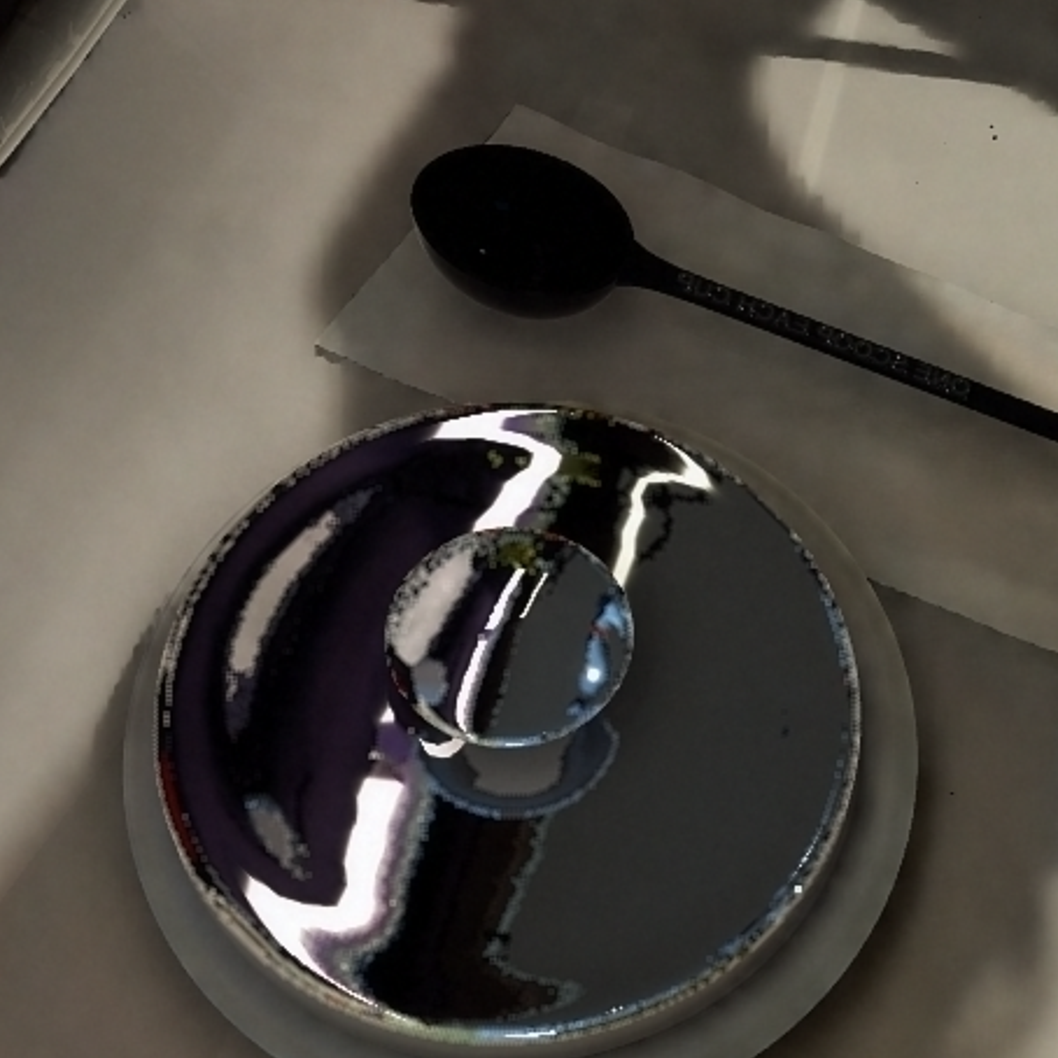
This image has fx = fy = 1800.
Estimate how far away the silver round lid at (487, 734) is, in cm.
32.4
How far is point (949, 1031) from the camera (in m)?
0.339
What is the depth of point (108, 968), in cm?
33.3
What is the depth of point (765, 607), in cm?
34.2
